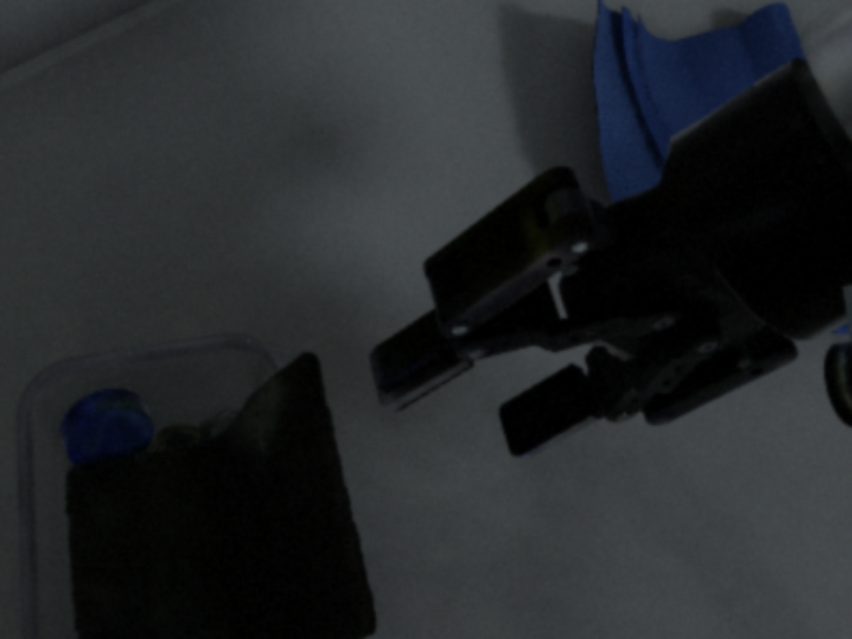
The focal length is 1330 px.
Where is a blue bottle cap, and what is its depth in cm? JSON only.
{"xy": [92, 434], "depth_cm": 57.6}
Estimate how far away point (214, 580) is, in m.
0.544
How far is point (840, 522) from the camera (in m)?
0.564
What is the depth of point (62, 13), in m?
0.743
